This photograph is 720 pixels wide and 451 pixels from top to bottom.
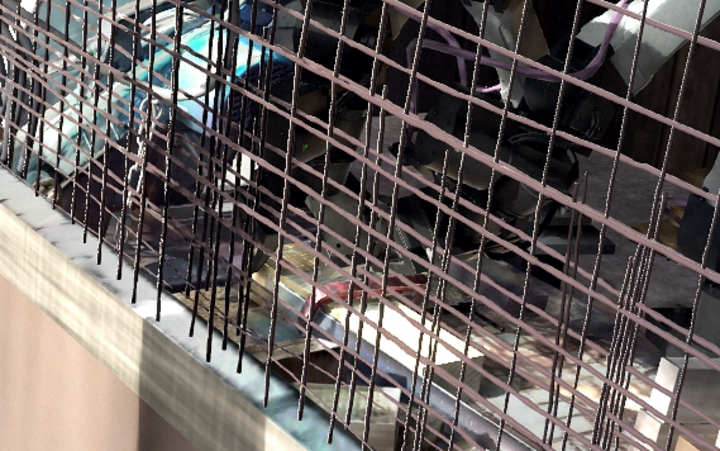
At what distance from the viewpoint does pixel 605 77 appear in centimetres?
120.4

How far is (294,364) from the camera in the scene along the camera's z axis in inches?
47.10

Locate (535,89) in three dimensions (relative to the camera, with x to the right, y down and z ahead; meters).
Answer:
(0.145, -0.112, 1.235)

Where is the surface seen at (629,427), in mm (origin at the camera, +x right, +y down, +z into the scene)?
(102, 76, 564)

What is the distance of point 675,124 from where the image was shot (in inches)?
20.91

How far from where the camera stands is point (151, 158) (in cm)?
169.8

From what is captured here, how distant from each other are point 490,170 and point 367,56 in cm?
19.2

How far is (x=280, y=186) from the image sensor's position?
1.412 metres

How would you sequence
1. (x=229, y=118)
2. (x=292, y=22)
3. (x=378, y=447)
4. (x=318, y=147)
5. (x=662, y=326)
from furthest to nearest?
(x=292, y=22), (x=662, y=326), (x=318, y=147), (x=378, y=447), (x=229, y=118)

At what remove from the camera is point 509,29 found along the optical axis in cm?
158.3

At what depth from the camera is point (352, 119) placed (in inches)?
53.81

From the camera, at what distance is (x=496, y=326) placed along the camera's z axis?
4.804ft

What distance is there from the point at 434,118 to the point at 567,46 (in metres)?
0.132

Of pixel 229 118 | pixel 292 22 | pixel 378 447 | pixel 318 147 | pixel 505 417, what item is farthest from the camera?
pixel 292 22

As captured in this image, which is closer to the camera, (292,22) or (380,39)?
(380,39)

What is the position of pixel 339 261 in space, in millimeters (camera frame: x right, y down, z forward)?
(-19, 33, 1381)

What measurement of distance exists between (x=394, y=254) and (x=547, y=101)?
47.6cm

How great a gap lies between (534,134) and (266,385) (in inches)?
19.24

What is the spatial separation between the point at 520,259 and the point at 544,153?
1.940 ft

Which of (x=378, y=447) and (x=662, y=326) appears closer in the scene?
(x=378, y=447)

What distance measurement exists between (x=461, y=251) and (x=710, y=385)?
0.365 meters

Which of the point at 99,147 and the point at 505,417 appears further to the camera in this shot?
the point at 99,147

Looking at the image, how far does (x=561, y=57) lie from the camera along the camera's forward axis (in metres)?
1.238
